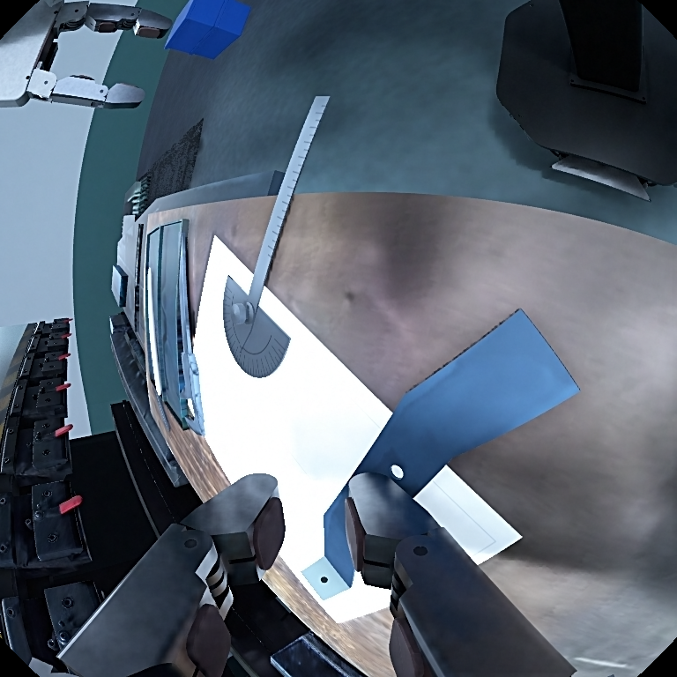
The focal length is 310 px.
| relative depth the surface at <314, 664> wrt the blue bent metal strip at <529, 369> | 11.6 centimetres. |
| depth reading for the vernier caliper at <189, 390> | 31.6 centimetres. |
| the protractor at <250, 353> or the white stick at <154, 358> farther away | The white stick. |
